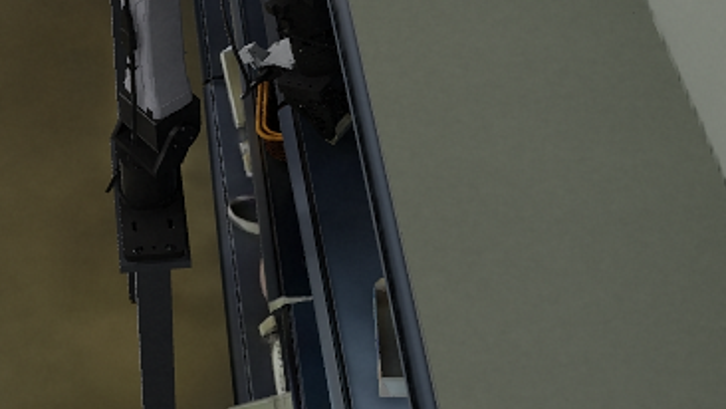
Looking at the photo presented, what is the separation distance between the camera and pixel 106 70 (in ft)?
11.48

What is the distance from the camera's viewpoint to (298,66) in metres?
2.07

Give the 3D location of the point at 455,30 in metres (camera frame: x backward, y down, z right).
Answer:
(-1.668, -0.166, 0.088)

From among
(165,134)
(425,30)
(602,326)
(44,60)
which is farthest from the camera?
(44,60)

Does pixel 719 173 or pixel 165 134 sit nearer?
pixel 719 173

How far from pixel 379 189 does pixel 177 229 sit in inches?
20.35

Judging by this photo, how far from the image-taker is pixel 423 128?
1570mm

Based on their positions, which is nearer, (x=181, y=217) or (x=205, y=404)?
(x=181, y=217)

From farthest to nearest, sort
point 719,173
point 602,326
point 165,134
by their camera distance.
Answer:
1. point 165,134
2. point 719,173
3. point 602,326

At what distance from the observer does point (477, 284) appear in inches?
56.68

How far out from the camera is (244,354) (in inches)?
115.00

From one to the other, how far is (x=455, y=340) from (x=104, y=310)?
69.03 inches

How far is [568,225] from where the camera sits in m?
1.49

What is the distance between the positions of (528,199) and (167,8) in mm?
512

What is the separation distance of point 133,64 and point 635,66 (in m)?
0.56

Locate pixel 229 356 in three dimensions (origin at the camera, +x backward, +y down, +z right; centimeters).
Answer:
(-301.1, 26.0, -23.0)

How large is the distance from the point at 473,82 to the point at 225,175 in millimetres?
1603

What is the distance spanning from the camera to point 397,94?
5.250 ft

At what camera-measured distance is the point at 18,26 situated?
3577mm

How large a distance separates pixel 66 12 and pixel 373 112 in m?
2.15

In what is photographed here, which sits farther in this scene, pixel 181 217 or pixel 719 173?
pixel 181 217

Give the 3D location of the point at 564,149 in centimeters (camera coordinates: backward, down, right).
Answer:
(-155.9, -4.9, 18.1)

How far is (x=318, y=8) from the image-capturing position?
2012 millimetres
